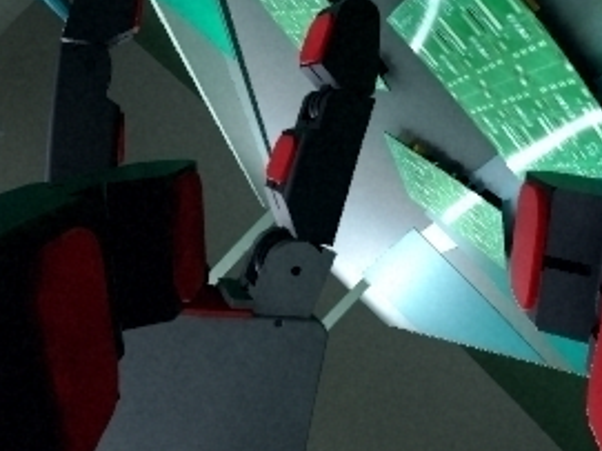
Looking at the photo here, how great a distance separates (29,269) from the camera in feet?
0.222

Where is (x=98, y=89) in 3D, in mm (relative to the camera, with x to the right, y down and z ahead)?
(-99, -69, 251)

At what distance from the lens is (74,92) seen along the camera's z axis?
247 mm

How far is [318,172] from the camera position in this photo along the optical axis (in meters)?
0.298

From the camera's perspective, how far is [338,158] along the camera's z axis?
300 mm

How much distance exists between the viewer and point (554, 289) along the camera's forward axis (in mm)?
125

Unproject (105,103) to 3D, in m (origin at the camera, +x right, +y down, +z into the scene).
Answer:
(-0.096, -0.063, 0.254)

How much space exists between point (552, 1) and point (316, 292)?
0.203 m

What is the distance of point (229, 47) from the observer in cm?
76.9

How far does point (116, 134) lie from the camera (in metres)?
0.259

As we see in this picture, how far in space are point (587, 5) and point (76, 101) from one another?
0.789 ft

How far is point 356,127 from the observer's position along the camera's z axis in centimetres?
29.9

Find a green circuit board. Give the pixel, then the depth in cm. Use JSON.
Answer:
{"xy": [449, 27], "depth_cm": 29.4}

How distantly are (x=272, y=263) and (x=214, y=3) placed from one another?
471mm
